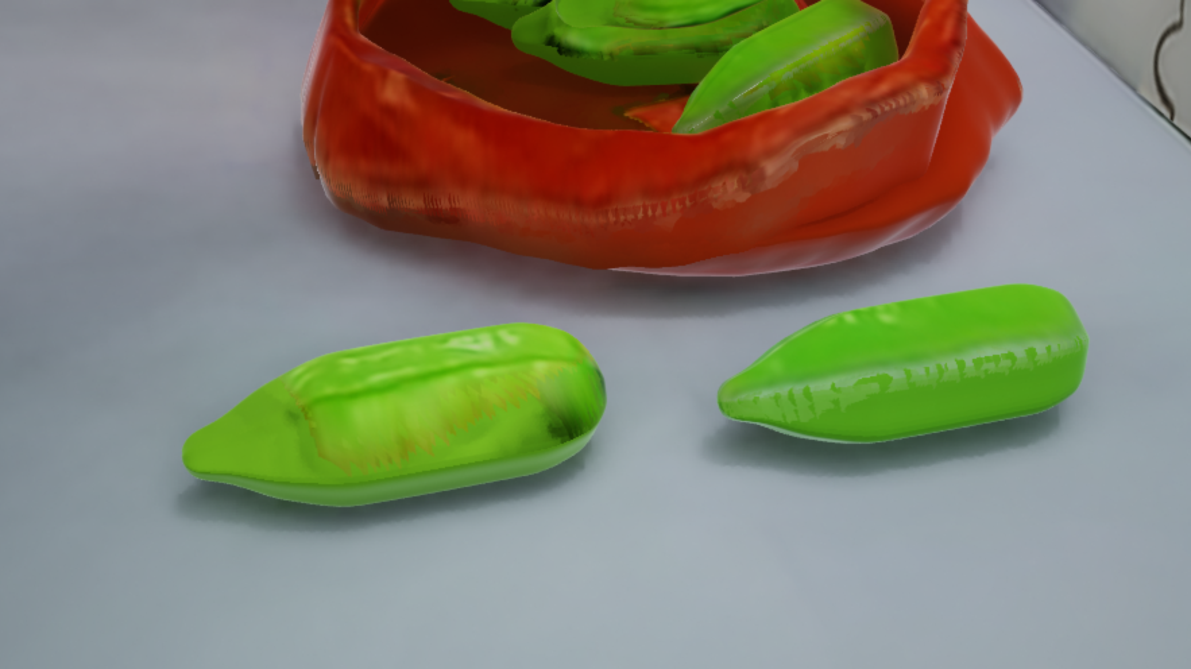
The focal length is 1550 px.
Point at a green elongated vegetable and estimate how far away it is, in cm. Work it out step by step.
Position in the image: (830, 359)
Opposite edges: (716, 400), (1089, 338)
Apparent size = sqrt((1089 - 716)^2 + (400 - 338)^2) = 378 px
Real size: about 12.3 cm
Depth = focal length * real size / apparent size = 1550 * 12.3 / 378 = 50.4 cm
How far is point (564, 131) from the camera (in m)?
0.520
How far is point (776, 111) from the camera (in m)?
0.516
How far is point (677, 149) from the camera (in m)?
0.514
